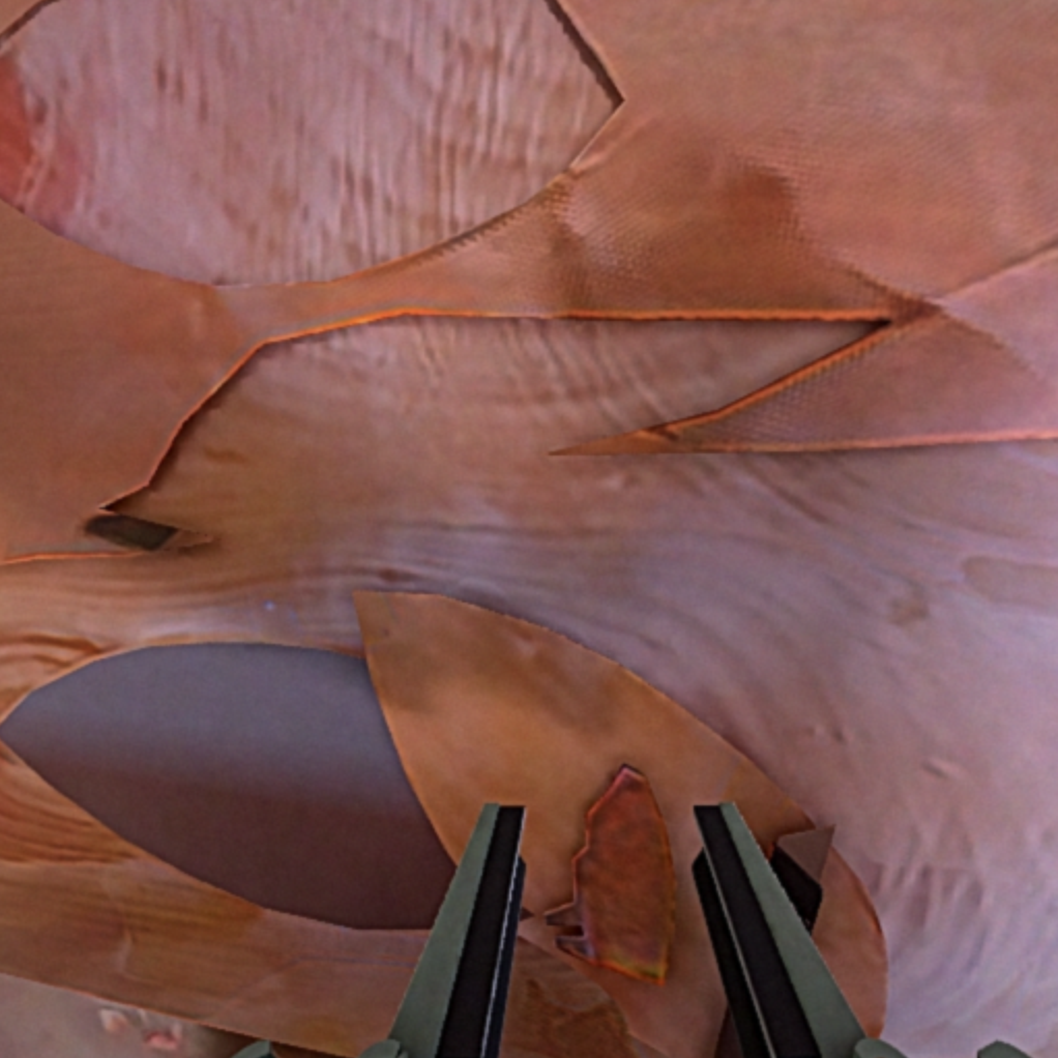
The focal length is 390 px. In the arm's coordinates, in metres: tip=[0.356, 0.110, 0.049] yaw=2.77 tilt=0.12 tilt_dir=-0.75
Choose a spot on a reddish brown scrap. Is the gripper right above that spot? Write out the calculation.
Reddish brown scrap: at (636, 901)
Spot straight below the gripper: (612, 750)
Offset right in the picture ≈ 0.010 m
Offset up in the picture ≈ -0.066 m
Picture right, in the arm's axes = (cos(yaw), sin(yaw)) = (cos(2.77), sin(2.77)) = (-0.932, 0.363)
Picture up, in the arm's axes = (-sin(yaw), cos(yaw)) = (-0.363, -0.932)
Move = offset right × picture right + offset up × picture up = 0.010 × (-0.932, 0.363) + (-0.066) × (-0.363, -0.932) = (0.015, 0.065) m
Target = tip + move = (0.356, 0.110) + (0.015, 0.065) = (0.371, 0.175) m
Length of the move = √(0.015² + 0.065²) = 0.067 m
Lined up (within 0.02 m)? 0.067 ≥ 0.02, so no
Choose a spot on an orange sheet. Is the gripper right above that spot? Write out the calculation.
Orange sheet: at (823, 119)
Spot straight below the gripper: (612, 750)
Offset right in the picture ≈ 0.068 m
Offset up in the picture ≈ 0.222 m
Picture right, in the arm's axes = (cos(yaw), sin(yaw)) = (cos(2.77), sin(2.77)) = (-0.932, 0.363)
Picture up, in the arm's axes = (-sin(yaw), cos(yaw)) = (-0.363, -0.932)
Move = offset right × picture right + offset up × picture up = 0.068 × (-0.932, 0.363) + 0.222 × (-0.363, -0.932) = (-0.144, -0.182) m
Target = tip + move = (0.356, 0.110) + (-0.144, -0.182) = (0.212, -0.072) m
Length of the move = √((-0.144)² + (-0.182)²) = 0.232 m
Lined up (within 0.02 m)? 0.232 ≥ 0.02, so no
